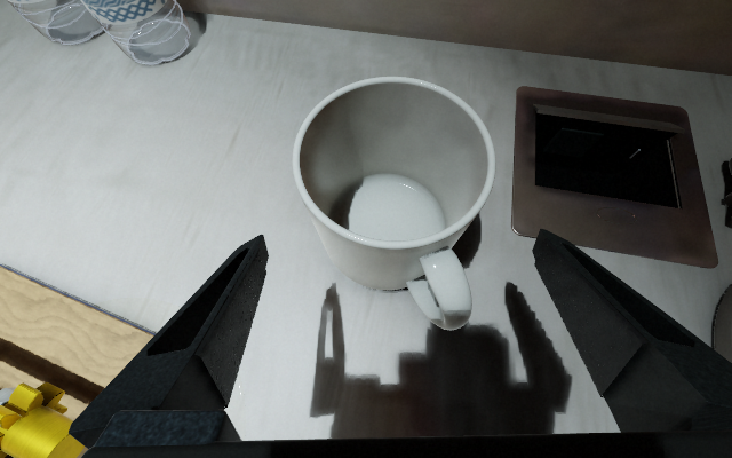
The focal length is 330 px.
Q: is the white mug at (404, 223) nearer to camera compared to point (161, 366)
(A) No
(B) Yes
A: A
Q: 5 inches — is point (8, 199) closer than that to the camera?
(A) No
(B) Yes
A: A
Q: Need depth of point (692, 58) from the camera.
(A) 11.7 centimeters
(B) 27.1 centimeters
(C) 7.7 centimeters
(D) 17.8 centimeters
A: B
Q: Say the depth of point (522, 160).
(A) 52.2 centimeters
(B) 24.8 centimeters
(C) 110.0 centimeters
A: B
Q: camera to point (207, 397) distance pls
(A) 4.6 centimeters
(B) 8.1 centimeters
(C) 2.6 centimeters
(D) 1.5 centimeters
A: B
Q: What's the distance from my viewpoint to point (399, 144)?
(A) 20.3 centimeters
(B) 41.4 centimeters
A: A
